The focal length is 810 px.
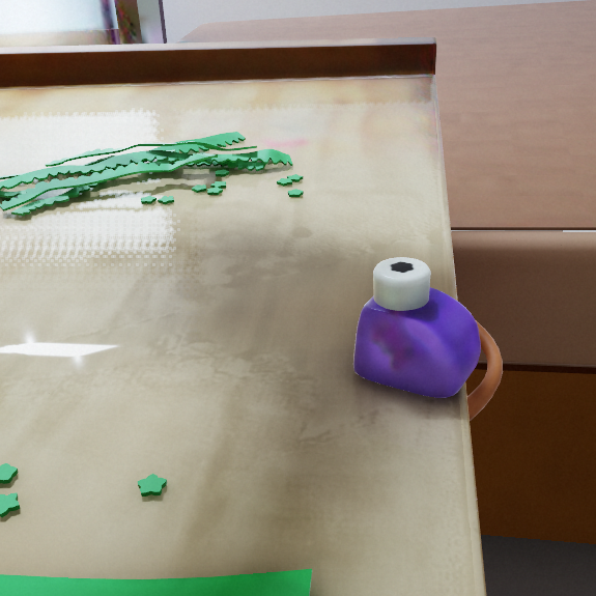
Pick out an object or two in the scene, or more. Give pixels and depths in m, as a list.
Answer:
- purple craft punch [389,346]: 0.224 m
- green strip [119,160]: 0.387 m

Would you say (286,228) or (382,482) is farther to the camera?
(286,228)

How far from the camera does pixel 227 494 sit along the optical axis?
0.632ft

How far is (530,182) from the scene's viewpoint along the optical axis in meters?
1.083

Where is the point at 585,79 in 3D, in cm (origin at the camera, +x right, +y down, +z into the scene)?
(51.4, -39.1, 150.4)

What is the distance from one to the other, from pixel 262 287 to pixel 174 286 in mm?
32

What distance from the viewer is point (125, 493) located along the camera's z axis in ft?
0.637

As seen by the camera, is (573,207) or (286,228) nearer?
(286,228)

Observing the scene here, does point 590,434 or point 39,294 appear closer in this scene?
point 39,294

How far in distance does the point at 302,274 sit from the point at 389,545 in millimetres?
133

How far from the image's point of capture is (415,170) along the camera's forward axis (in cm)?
38.0

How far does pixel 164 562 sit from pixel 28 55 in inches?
18.36

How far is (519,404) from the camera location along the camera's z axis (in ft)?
3.483

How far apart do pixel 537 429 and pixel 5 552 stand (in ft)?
3.216

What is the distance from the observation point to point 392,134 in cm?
42.8

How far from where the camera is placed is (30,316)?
10.81 inches

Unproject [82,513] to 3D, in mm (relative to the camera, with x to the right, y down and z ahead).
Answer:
(-51, 51, 189)

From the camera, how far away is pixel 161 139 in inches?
17.38
